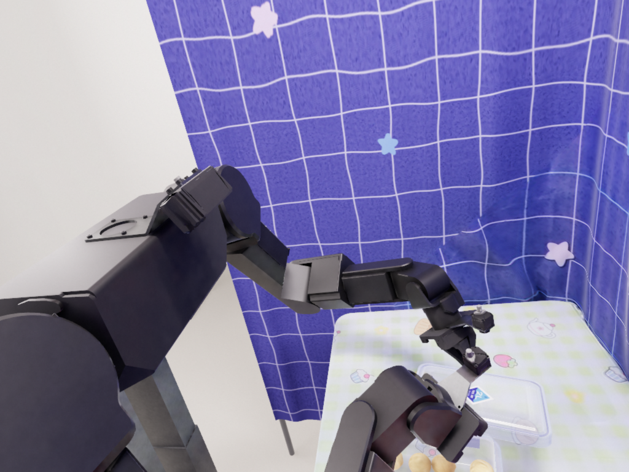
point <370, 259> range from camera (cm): 106
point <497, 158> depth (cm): 88
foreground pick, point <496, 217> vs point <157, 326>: point <157, 326>
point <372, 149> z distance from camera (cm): 93
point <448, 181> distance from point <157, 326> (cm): 74
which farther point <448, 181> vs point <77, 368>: point <448, 181>
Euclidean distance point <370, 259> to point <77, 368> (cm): 83
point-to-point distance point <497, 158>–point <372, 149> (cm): 27
